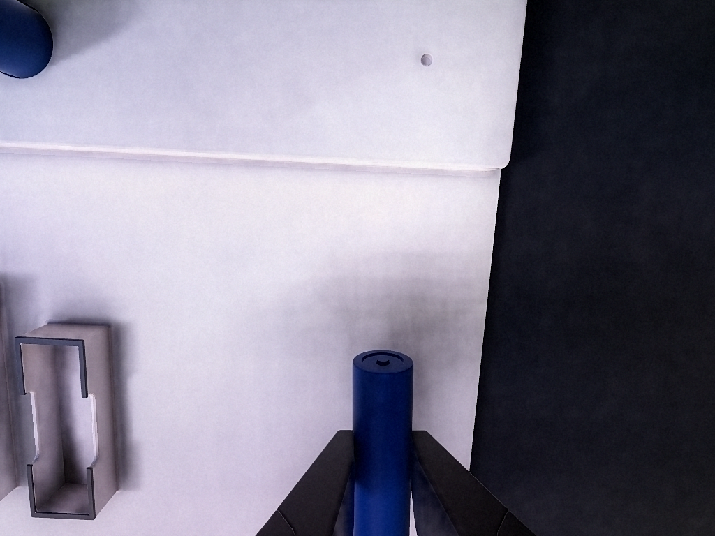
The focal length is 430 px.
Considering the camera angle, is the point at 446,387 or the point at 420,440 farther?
the point at 446,387

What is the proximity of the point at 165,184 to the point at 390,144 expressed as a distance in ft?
0.209

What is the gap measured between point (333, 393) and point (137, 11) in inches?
4.38

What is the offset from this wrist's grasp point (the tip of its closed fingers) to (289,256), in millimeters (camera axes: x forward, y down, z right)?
(15, -49, -24)

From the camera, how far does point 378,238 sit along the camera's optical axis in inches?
4.85

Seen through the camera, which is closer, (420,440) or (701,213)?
(420,440)

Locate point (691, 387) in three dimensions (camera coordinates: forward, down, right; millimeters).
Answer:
(138, 38, 106)

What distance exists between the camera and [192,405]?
0.434 feet

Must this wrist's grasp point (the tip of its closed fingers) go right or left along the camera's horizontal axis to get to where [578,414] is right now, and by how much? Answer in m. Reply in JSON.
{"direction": "right", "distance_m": 0.066}

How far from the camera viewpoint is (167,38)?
0.102 meters

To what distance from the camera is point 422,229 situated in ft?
0.402

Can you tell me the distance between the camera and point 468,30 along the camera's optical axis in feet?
0.331

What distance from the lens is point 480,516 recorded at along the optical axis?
2.85 inches

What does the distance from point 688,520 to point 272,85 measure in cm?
18.9

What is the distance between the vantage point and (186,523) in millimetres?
140

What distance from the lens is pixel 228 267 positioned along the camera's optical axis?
0.409 feet

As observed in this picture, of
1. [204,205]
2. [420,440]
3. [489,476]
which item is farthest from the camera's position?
[489,476]

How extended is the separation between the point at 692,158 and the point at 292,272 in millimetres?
120

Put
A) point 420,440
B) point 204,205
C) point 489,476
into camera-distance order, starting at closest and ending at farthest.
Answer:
point 420,440
point 204,205
point 489,476

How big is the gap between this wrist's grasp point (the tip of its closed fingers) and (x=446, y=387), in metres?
0.032

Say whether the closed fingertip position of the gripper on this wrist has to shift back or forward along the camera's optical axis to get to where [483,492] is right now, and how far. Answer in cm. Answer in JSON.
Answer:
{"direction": "back", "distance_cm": 3.0}

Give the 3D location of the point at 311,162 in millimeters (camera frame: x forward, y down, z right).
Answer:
(119, -29, -13)

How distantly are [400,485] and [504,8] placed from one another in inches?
4.50

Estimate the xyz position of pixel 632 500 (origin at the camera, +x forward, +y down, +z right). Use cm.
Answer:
(14.5, 7.8, 9.2)

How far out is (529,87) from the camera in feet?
0.402

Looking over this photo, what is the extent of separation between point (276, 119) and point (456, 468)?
0.088m

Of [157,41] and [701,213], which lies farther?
[701,213]
